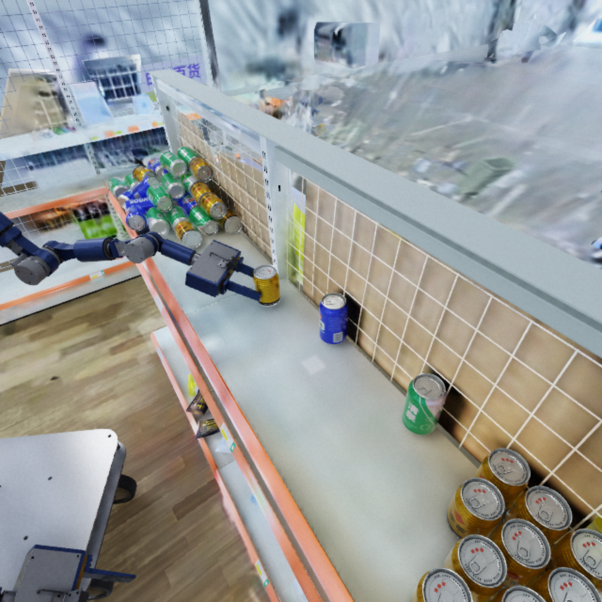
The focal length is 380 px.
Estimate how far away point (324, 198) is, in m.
0.840
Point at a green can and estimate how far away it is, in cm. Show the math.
Location: (173, 160)
Edges: (161, 154), (184, 173)
Size in the image = √((184 - 161)² + (173 - 154)²) = 30 px
Real size ≈ 11.3 cm
Depth = focal length · real size / size in the image = 380 · 11.3 / 30 = 143.1 cm
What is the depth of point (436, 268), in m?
0.628
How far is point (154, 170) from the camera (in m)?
1.482
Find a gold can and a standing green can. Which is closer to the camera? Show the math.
Gold can: pixel (266, 277), depth ≈ 95.1 cm
Standing green can: pixel (426, 400), depth ≈ 65.7 cm
Compare the depths: 65.7 < 95.1
Closer: standing green can
